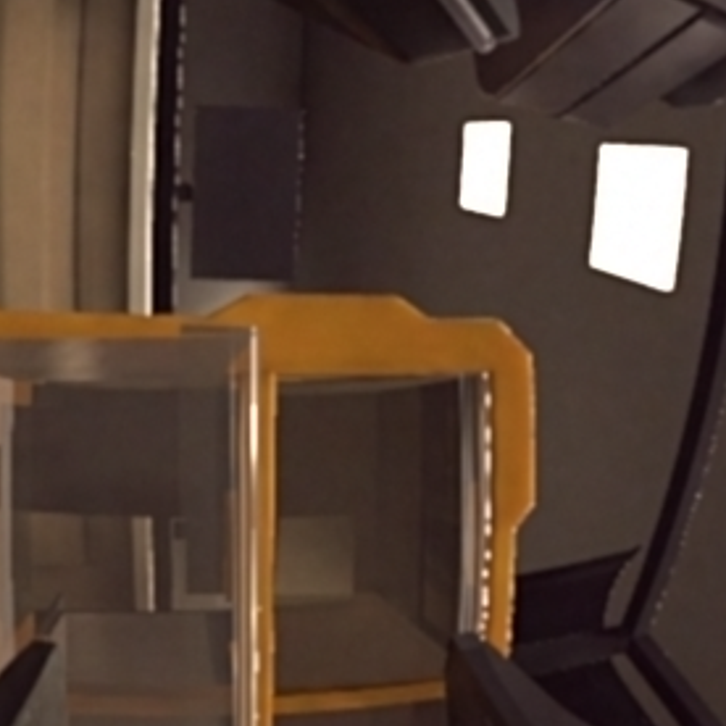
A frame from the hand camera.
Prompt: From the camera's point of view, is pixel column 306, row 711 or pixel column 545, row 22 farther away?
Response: Pixel column 306, row 711.

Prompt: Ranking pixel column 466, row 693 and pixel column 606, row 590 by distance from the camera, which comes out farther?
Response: Pixel column 606, row 590.

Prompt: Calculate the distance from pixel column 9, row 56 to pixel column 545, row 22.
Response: 65.3 in.

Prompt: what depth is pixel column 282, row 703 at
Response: 8.5 in.

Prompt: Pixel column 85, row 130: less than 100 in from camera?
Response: Yep.

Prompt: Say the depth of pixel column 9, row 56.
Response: 51.9 in.

